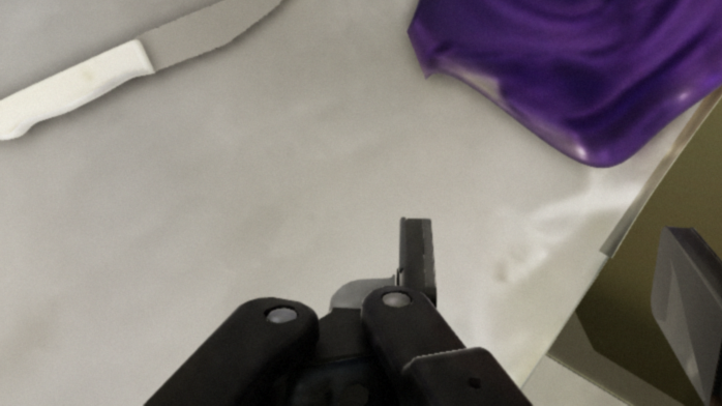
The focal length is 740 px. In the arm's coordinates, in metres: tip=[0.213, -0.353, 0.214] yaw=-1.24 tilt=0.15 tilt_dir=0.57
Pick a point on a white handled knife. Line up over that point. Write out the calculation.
White handled knife: pixel (30, 99)
Where the gripper would land: (485, 135)
Gap right in the image ≈ -0.224 m
Gap up in the image ≈ 0.008 m
Image right, in the arm's axes = (cos(yaw), sin(yaw)) = (cos(-1.24), sin(-1.24)) = (0.325, -0.946)
Image up, in the arm's axes = (-sin(yaw), cos(yaw)) = (0.946, 0.325)
Move = gap right × image right + gap up × image up = -0.224 × (0.325, -0.946) + 0.008 × (0.946, 0.325) = (-0.065, 0.215) m
New position = tip + move = (0.213, -0.353) + (-0.065, 0.215) = (0.148, -0.138) m
Length of the move = √((-0.065)² + 0.215²) = 0.225 m
Already lined up (within 0.02 m)? 0.225 ≥ 0.02, so no
